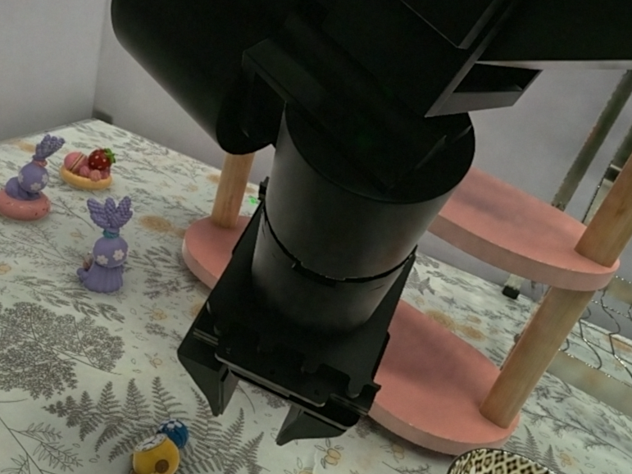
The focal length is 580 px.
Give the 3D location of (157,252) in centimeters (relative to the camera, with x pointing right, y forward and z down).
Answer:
(-17.4, 63.5, 1.7)

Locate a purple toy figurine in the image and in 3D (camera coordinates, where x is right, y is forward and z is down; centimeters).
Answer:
(98, 275), at (-20.0, 53.0, 3.6)

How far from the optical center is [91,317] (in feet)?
1.644

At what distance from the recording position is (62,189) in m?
0.694

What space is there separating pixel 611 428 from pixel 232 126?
587mm

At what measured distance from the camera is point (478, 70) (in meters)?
0.174

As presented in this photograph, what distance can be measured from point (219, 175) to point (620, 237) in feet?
2.001

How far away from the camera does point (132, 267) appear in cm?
59.2

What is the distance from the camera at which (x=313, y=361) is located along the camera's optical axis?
0.783ft

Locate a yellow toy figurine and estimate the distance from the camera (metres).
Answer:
(153, 459), 0.358 metres

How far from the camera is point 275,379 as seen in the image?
0.237m

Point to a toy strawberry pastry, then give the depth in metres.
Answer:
(93, 171), 0.702 metres

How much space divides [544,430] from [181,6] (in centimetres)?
53.6

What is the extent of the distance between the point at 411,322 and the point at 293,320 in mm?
398

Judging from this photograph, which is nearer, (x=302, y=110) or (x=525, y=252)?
(x=302, y=110)

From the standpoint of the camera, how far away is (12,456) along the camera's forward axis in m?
0.356

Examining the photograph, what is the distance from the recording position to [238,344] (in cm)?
24.2

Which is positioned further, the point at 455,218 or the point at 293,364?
the point at 455,218

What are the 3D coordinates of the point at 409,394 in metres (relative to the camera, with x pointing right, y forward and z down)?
(0.081, 0.498, 0.136)

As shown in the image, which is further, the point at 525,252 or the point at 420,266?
the point at 420,266
